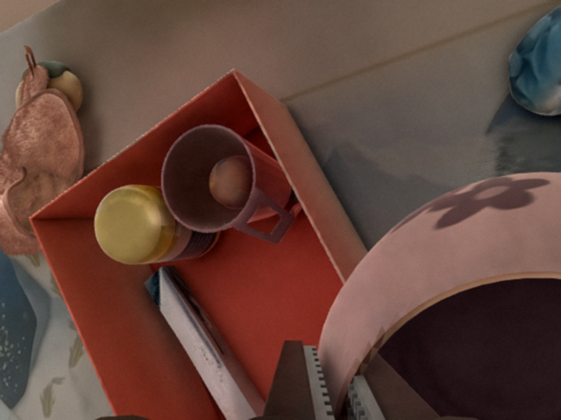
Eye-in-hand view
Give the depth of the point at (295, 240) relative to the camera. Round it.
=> Maybe 0.42m.
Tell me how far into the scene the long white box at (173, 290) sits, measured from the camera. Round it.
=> 0.44m, roughly.
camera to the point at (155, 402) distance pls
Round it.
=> Roughly 0.40m from the viewpoint.
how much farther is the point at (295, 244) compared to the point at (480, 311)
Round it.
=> 0.24m more distance.
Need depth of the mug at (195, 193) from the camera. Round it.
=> Maybe 0.38m.
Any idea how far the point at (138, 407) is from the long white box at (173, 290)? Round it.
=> Around 0.10m, point to point.
